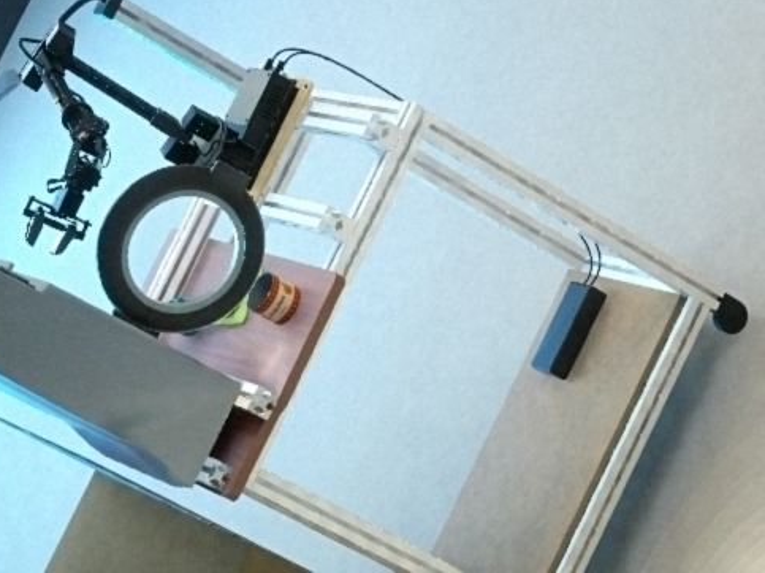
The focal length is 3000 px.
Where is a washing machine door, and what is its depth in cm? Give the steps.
Location: (173, 254)
Endpoints: (96, 269), (264, 227)
Apparent size = sqrt((264 - 96)^2 + (269 - 227)^2) = 173 px
Physical size ≈ 25.4 cm
Depth = focal length * physical size / apparent size = 3000 * 25.4 / 173 = 440.5 cm
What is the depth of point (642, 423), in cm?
474.4
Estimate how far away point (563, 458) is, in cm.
481.7
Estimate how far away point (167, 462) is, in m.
4.353
